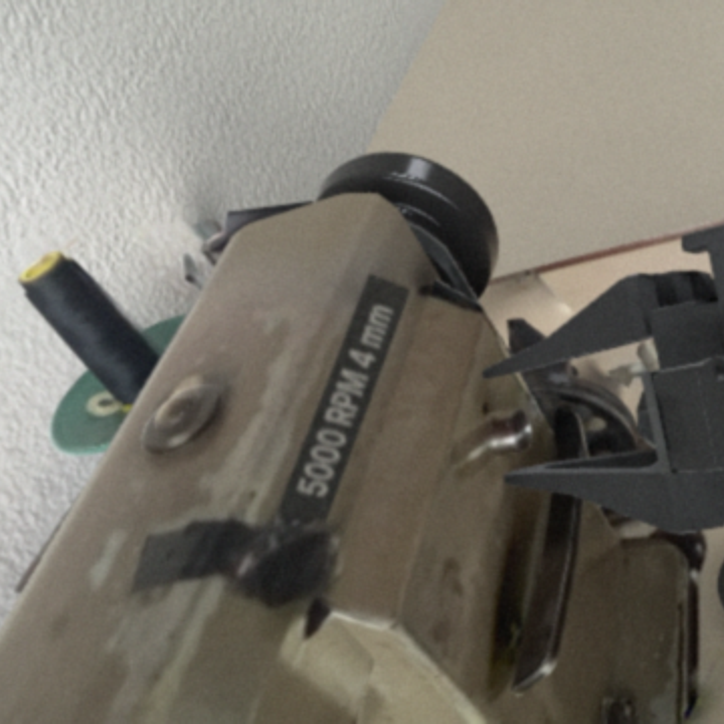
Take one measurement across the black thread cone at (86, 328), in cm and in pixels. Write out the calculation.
Physical size: about 4.1 cm
Endpoints: (68, 345), (116, 301)
Size in the image = sqrt((116 - 68)^2 + (345 - 301)^2) = 65 px
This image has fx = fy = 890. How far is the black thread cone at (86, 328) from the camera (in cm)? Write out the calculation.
Depth = focal length * physical size / size in the image = 890 * 4.1 / 65 = 56.1 cm
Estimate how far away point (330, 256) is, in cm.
31.3
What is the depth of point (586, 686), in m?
0.377
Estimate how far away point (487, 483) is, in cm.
33.2
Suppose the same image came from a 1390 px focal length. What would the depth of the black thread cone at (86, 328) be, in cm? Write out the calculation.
Depth = focal length * physical size / size in the image = 1390 * 4.1 / 65 = 87.7 cm
